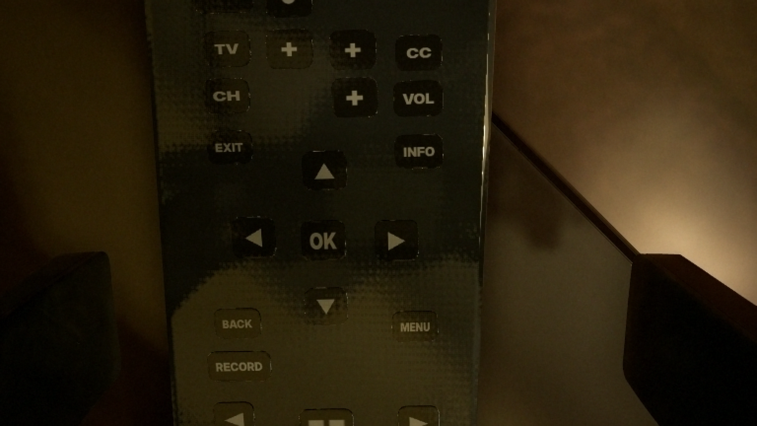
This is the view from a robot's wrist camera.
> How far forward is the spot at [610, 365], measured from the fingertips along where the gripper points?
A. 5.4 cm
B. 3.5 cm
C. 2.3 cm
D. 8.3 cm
C
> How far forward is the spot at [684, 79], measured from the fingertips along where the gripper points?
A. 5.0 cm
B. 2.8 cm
B
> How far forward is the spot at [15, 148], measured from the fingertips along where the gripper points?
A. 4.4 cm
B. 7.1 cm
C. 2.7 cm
C
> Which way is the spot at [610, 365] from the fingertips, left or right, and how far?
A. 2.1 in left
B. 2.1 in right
B
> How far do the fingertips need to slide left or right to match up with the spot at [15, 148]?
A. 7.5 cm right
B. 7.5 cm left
B
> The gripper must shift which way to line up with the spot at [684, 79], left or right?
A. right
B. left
A
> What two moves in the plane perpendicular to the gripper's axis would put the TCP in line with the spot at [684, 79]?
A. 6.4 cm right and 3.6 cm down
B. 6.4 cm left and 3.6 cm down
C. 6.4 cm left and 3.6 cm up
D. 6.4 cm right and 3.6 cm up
D
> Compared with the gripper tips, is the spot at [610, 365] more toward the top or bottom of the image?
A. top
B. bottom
B
